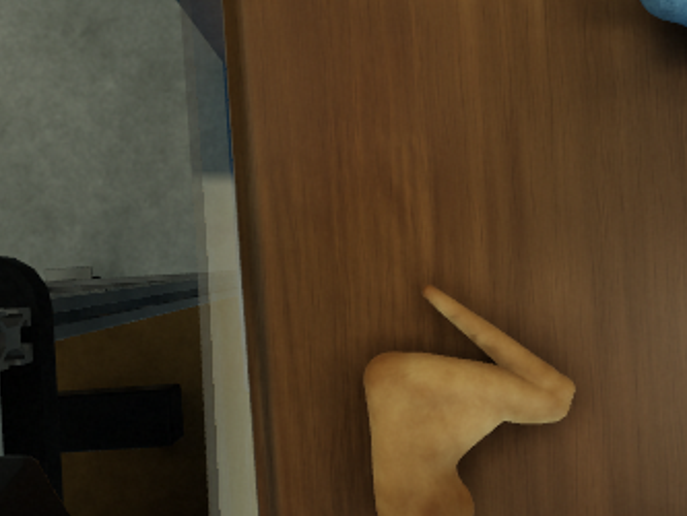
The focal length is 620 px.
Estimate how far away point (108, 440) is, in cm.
64.4
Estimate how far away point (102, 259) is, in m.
0.856
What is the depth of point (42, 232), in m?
0.858
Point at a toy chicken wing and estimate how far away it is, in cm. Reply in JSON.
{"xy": [423, 428], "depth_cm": 16.5}
